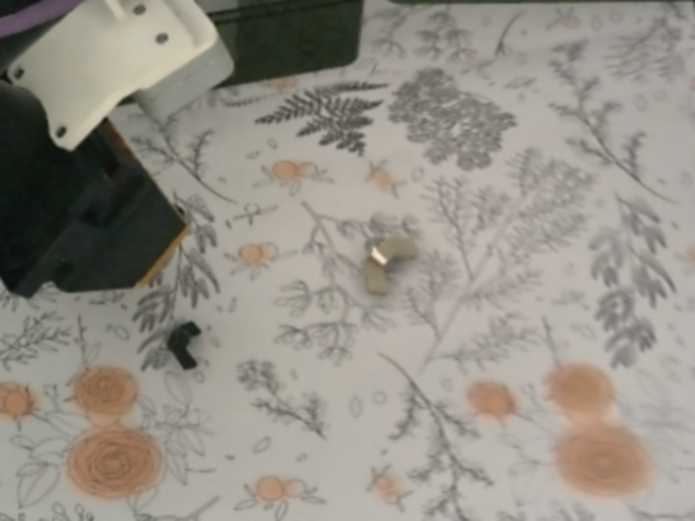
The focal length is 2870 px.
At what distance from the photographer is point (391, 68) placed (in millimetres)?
1376

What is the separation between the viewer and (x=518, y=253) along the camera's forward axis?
1286mm

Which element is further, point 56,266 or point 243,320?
point 243,320

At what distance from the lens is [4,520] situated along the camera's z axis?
3.808 ft

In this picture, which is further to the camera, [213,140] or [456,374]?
[213,140]

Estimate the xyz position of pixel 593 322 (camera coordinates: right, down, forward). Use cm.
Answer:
(10.7, 2.7, 125.6)

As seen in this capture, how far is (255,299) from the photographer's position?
1.258m

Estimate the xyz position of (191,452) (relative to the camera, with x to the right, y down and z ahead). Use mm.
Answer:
(-65, 80, 1191)

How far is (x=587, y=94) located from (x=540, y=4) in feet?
0.231

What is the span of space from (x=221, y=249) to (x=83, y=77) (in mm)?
160

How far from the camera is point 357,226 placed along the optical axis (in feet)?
4.247

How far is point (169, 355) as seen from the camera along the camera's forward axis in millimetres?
1231

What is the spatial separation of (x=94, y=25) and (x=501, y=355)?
232 mm

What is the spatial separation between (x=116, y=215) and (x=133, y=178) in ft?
0.058

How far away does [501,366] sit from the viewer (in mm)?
1234

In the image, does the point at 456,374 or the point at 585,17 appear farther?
the point at 585,17

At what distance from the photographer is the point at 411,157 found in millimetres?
1330
